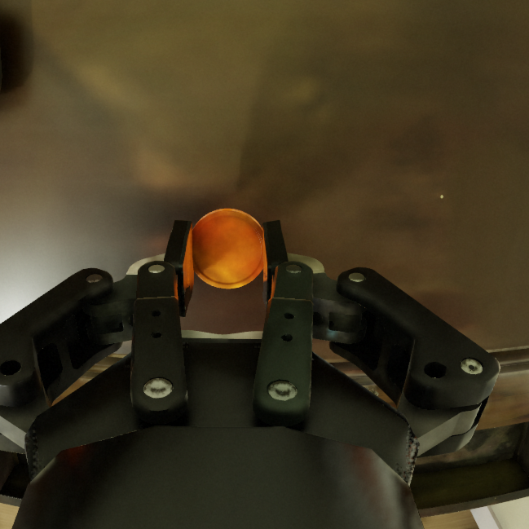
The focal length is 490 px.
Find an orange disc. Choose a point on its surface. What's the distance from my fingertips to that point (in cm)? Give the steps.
Where the fingertips would meet: at (227, 242), depth ≈ 19.3 cm
Orange disc: at (234, 245), depth ≈ 18.9 cm
Ahead = object depth − fingertip depth = 18.9 − 19.3 = -0.4 cm
Right of the fingertips ≈ 0.3 cm
Down from the fingertips ≈ 0.1 cm
Straight-line distance = √(ahead² + right² + down²) = √((-0.4)² + 0.3² + 0.1²) = 0.5 cm
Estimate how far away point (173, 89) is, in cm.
22.0
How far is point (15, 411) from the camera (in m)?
0.098
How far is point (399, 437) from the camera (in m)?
0.086
